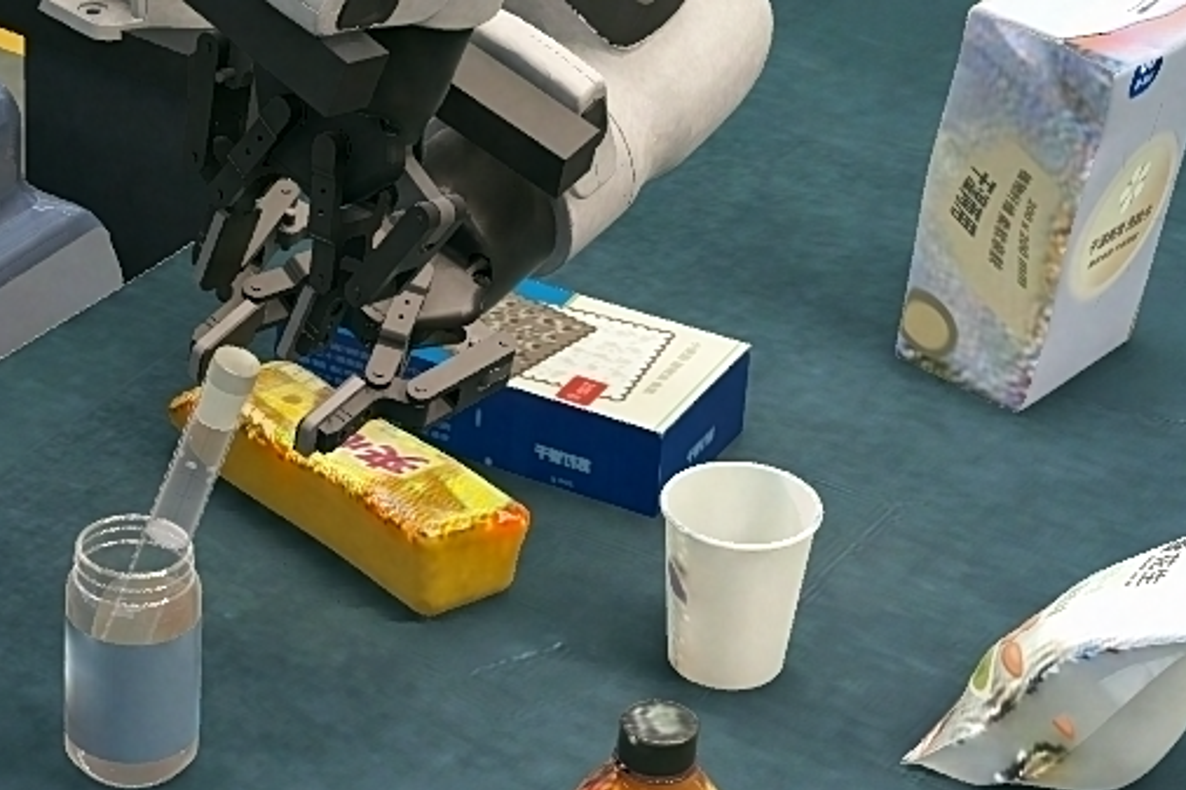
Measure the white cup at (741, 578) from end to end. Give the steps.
Physical size ~ 10.5 cm
Edge pixels: (741, 462), (741, 688)
Apparent size = 688 - 462 = 226 px
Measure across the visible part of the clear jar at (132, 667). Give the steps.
Physical size ~ 11.8 cm
Edge pixels: (130, 787), (135, 516)
Apparent size = sqrt((135 - 130)**2 + (787 - 516)**2) = 271 px
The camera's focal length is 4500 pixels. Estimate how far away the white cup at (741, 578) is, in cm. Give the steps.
Depth = focal length * physical size / apparent size = 4500 * 10.5 / 226 = 209.1 cm
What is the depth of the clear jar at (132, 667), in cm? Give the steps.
Depth = focal length * physical size / apparent size = 4500 * 11.8 / 271 = 195.9 cm
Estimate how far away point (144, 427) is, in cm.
222.9
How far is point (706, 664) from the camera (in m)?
2.06
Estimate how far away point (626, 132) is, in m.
2.01
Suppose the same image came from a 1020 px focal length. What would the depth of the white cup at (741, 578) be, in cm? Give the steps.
Depth = focal length * physical size / apparent size = 1020 * 10.5 / 226 = 47.4 cm
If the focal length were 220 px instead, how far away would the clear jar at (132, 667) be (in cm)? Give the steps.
Depth = focal length * physical size / apparent size = 220 * 11.8 / 271 = 9.6 cm
